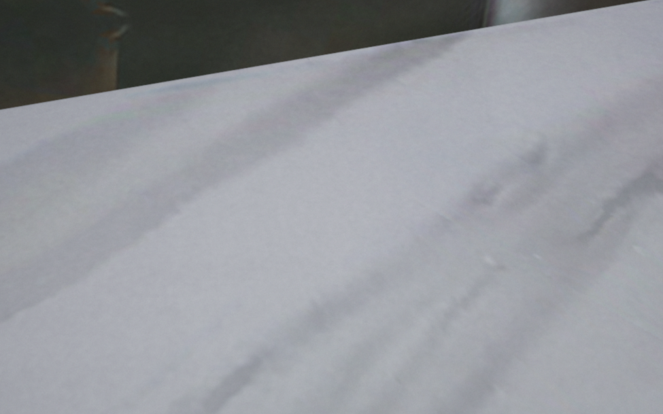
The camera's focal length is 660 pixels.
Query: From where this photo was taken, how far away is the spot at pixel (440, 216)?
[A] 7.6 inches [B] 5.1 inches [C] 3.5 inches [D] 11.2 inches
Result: D
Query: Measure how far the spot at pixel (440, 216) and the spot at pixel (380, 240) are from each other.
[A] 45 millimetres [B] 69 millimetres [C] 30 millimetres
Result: C
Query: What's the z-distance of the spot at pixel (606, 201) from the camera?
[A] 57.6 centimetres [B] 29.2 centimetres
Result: B
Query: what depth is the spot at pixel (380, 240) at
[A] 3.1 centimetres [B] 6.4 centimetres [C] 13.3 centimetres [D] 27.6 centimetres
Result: D
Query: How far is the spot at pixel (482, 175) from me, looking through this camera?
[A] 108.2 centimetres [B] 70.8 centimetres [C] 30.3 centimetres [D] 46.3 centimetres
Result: C
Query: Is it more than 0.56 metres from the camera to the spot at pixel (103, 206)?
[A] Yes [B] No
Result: B
